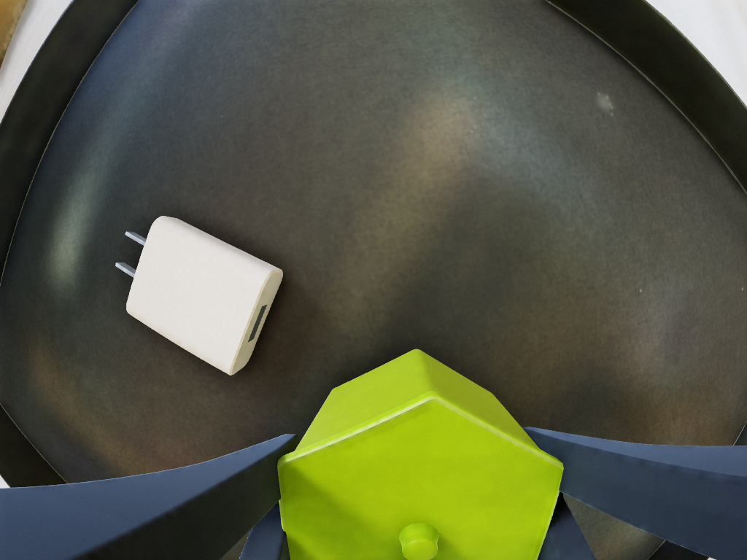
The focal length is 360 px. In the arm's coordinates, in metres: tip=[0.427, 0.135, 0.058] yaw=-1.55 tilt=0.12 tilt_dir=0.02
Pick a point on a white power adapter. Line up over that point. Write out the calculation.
White power adapter: at (194, 303)
Where the gripper would land: (403, 425)
Error right in the image ≈ -0.061 m
Error up in the image ≈ 0.032 m
Image right, in the arm's axes = (cos(yaw), sin(yaw)) = (cos(-1.55), sin(-1.55)) = (0.021, -1.000)
Image up, in the arm's axes = (-sin(yaw), cos(yaw)) = (1.000, 0.021)
Move = error right × image right + error up × image up = -0.061 × (0.021, -1.000) + 0.032 × (1.000, 0.021) = (0.031, 0.062) m
Target = tip + move = (0.427, 0.135) + (0.031, 0.062) = (0.458, 0.197) m
Distance to move = √(0.031² + 0.062²) = 0.069 m
Lined up to begin with (within 0.02 m)? 0.069 ≥ 0.02, so no
